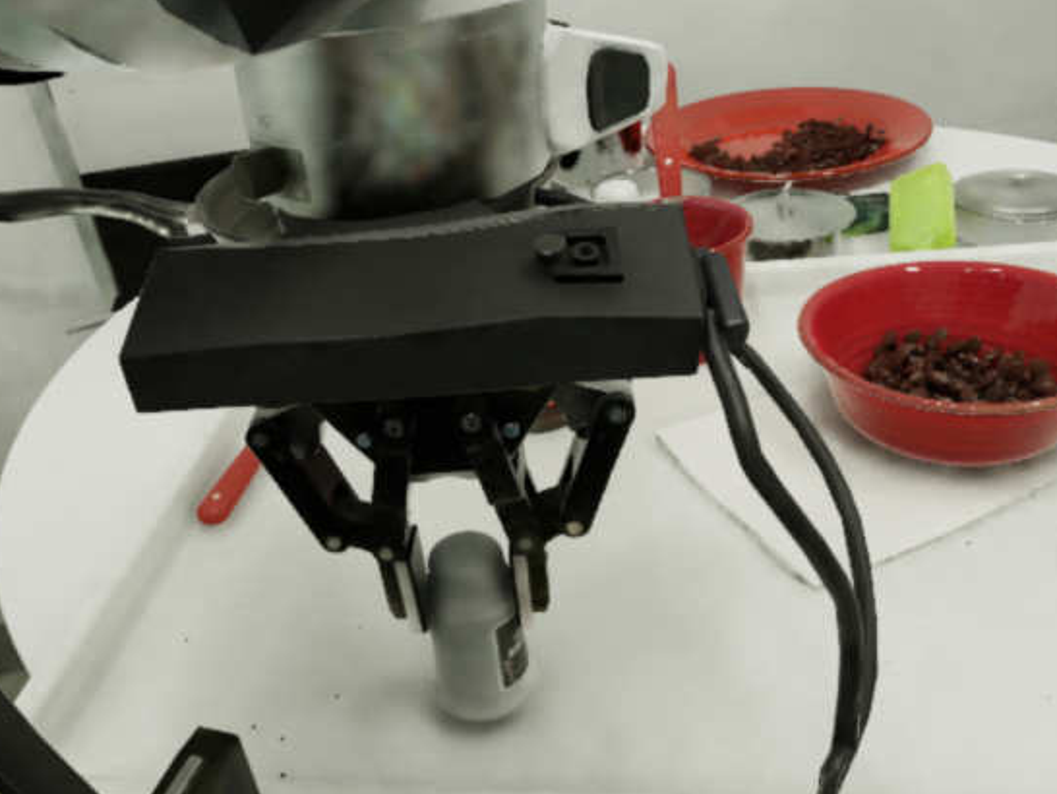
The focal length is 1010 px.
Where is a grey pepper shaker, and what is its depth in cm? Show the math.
Pixel: (467, 616)
Opposite edges: (445, 536), (495, 720)
Size in pixels = √((495 − 445)² + (720 − 536)²) = 191 px
Physical size ≈ 7.8 cm
Depth = focal length × physical size ÷ size in pixels = 1010 × 7.8 ÷ 191 = 41.2 cm
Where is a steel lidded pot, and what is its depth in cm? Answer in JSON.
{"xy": [1013, 233], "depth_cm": 71.7}
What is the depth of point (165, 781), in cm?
27.8
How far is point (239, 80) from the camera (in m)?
0.274
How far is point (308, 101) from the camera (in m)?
0.255
